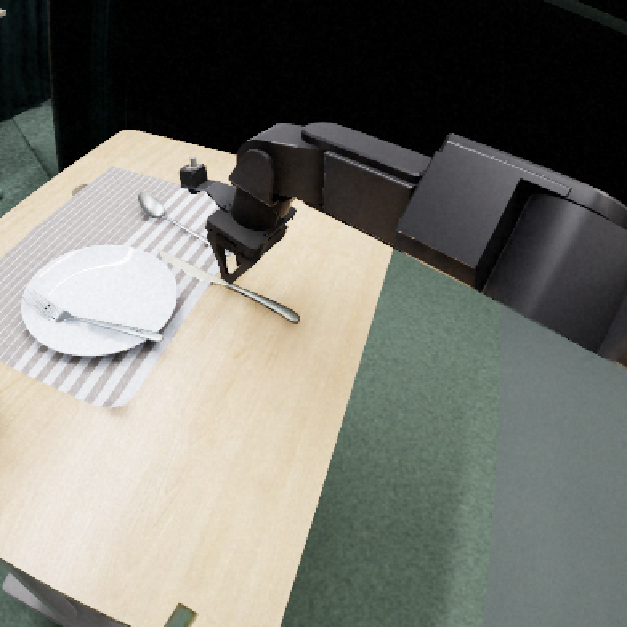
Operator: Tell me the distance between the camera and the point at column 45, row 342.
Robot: Approximately 54.3 cm
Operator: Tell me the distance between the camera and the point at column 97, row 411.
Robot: Approximately 51.3 cm
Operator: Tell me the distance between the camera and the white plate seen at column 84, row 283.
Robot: Approximately 64.0 cm
